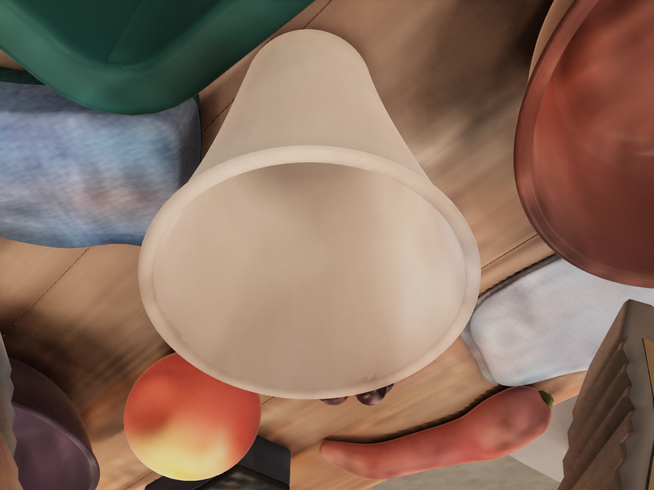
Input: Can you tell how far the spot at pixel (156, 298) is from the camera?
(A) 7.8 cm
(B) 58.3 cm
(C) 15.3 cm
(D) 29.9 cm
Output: C
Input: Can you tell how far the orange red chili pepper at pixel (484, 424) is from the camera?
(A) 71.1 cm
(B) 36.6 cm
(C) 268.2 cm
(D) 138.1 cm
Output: B
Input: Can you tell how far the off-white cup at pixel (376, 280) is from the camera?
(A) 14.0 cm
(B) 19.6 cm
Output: B
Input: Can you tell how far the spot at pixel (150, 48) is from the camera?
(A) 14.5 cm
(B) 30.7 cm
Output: A
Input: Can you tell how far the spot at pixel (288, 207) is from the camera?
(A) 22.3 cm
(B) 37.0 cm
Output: A
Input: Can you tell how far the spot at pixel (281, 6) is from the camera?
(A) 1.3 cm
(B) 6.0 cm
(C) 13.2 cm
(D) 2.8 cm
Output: C
